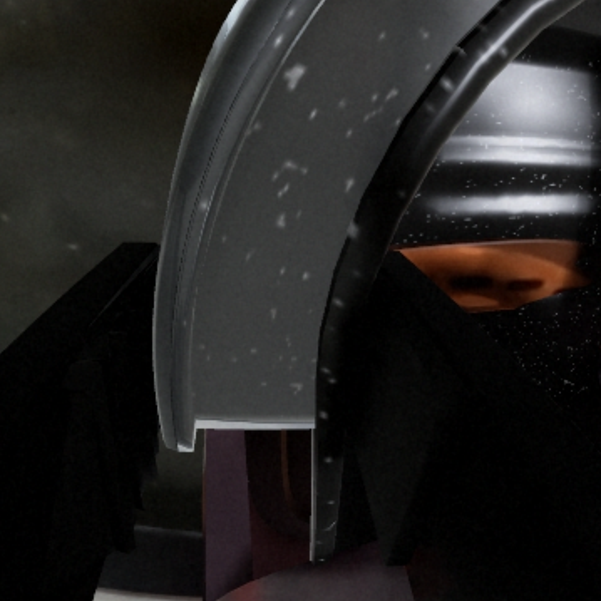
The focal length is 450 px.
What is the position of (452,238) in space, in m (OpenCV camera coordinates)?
(0.067, -0.027, 0.189)

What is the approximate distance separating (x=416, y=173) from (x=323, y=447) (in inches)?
1.69

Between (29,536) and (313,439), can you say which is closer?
(29,536)

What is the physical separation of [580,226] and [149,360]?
0.209 metres

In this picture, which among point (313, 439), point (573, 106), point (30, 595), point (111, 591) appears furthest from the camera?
point (111, 591)

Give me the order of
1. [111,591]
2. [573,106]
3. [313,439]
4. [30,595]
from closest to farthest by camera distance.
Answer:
[30,595]
[313,439]
[573,106]
[111,591]

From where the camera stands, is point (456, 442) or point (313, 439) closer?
point (456, 442)

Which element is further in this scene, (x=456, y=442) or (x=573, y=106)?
(x=573, y=106)

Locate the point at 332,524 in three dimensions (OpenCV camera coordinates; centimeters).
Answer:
(0.7, 4.4, 8.2)

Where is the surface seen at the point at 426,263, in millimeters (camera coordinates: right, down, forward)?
(54, -16, 188)

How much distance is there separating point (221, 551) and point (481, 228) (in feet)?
0.552

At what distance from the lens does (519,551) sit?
0.091 ft

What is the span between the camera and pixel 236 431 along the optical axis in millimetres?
199

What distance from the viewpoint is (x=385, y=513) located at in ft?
0.171

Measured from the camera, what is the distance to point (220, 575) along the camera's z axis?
0.139 metres

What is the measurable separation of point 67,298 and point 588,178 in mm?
214

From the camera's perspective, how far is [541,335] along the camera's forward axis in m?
0.227

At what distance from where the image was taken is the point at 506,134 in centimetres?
16.4

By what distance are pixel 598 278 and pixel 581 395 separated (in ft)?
0.276

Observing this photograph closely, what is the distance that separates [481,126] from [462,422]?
0.156 metres

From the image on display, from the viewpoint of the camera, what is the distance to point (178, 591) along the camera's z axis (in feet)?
1.085

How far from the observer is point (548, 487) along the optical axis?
2.7 cm

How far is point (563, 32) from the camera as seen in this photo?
0.432 ft
